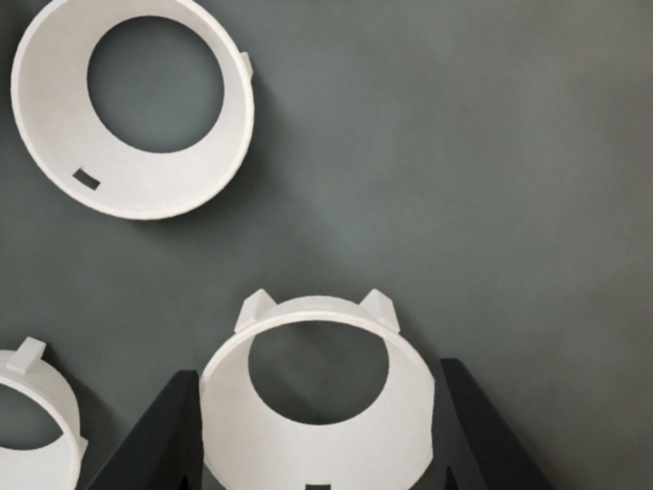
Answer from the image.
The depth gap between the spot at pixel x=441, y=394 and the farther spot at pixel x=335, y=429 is 3 cm.
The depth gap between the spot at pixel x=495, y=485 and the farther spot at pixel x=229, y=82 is 5 cm.
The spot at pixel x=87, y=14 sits 12 cm from the camera.
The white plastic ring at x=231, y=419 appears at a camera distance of 12 cm.
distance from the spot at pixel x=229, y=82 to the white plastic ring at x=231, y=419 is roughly 6 cm
